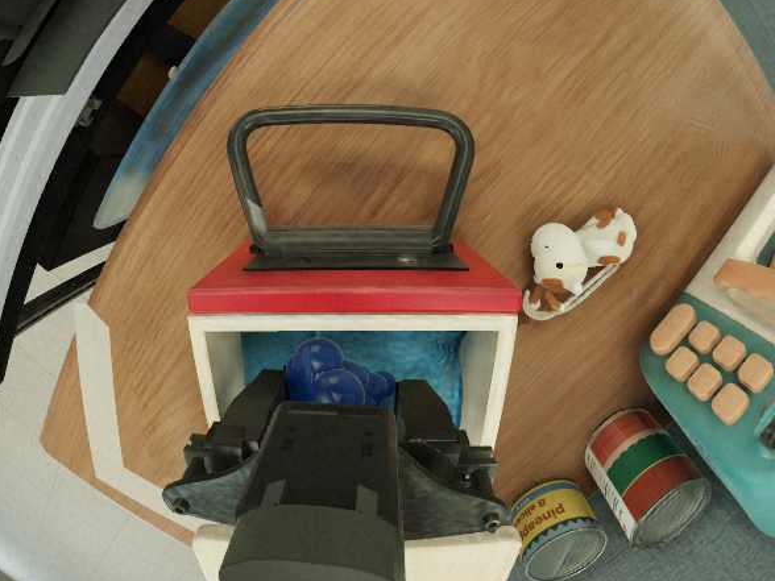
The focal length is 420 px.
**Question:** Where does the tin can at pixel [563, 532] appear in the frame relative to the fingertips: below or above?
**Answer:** Below.

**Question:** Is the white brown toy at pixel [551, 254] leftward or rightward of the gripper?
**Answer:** Right.

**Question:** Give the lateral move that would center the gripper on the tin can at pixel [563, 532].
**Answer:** 140 mm right.

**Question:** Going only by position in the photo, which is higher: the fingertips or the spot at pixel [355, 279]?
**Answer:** The spot at pixel [355, 279].

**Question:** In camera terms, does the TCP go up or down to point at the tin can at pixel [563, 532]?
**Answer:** Down.

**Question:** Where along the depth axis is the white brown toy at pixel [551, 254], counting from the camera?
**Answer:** 183 mm.

